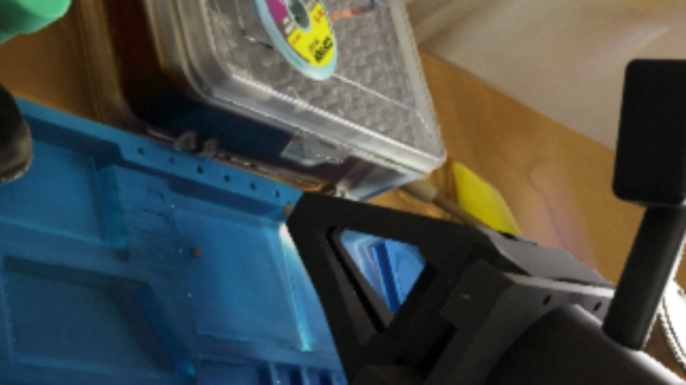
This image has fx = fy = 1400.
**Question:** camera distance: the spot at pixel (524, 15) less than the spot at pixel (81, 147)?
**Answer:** No

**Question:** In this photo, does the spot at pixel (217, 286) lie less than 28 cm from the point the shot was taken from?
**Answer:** No

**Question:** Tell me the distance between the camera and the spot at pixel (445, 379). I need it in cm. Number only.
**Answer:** 39.0

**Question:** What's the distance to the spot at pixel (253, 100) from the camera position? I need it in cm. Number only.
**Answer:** 45.6

